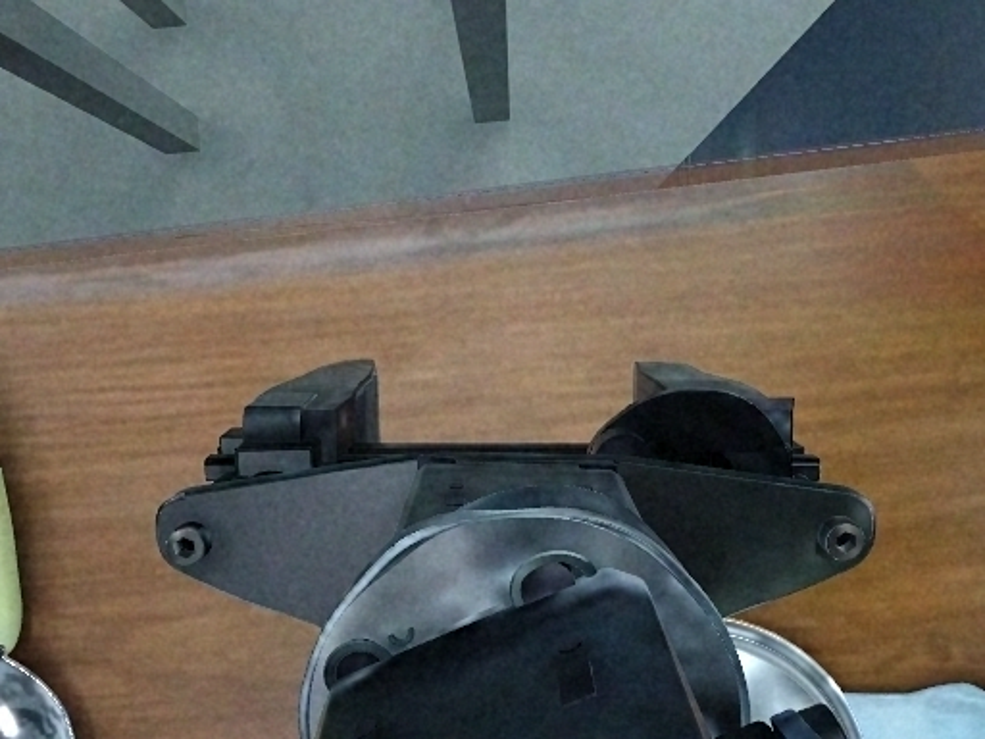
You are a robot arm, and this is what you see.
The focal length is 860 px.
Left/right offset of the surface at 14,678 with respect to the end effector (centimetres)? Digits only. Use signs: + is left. 14.1
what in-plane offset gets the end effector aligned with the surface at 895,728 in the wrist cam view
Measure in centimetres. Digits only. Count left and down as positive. (-11.1, 10.2)
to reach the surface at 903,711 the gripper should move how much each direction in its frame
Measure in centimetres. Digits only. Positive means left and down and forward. (-11.3, 9.7, 4.1)
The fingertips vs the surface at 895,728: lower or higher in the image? higher
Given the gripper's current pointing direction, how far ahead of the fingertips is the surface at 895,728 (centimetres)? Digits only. 4.0
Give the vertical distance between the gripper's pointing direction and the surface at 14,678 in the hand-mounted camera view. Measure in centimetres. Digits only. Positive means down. 9.1
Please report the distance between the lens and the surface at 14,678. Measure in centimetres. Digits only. 24.8
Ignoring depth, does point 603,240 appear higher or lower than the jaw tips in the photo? higher
